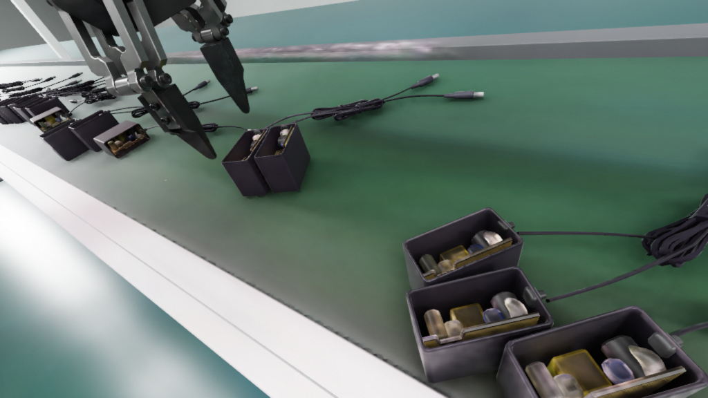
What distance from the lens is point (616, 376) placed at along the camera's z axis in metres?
0.100

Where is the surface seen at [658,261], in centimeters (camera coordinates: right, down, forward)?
(12.6, 2.6, 12.4)

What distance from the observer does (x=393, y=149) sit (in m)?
0.277

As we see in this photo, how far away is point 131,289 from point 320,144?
0.660 feet

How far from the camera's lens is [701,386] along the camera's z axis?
0.088 m

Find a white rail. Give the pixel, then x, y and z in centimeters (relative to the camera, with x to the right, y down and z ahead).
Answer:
(279, 359), at (-3.6, 7.8, 14.5)

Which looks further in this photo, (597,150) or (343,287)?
(597,150)

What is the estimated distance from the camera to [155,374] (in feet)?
0.563

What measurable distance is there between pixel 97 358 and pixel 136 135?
0.321 m

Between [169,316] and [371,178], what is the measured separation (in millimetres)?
176

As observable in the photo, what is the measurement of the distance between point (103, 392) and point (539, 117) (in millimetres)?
366

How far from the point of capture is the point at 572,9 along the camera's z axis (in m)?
0.422

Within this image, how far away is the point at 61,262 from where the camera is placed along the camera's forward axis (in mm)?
267

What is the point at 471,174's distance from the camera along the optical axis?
231 millimetres

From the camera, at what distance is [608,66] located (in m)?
0.297

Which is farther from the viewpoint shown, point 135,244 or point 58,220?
point 58,220

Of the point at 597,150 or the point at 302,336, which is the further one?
the point at 597,150

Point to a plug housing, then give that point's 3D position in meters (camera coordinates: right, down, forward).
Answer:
(458, 345), at (0.038, 0.054, 0.110)

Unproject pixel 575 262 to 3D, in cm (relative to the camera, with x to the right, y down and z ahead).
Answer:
(12.1, 3.5, 16.4)
